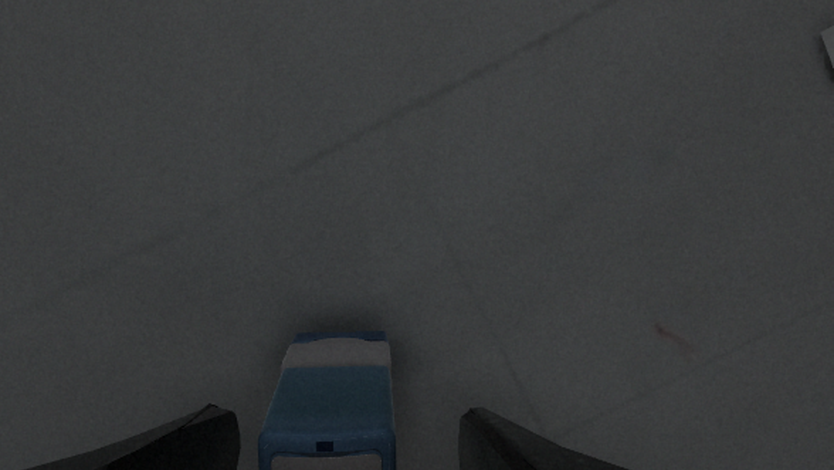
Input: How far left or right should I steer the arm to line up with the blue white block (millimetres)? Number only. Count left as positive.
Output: -4
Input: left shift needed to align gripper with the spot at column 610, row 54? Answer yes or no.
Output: no
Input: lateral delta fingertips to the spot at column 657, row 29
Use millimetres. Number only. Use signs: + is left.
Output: -73
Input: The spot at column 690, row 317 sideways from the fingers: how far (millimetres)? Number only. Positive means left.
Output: -86
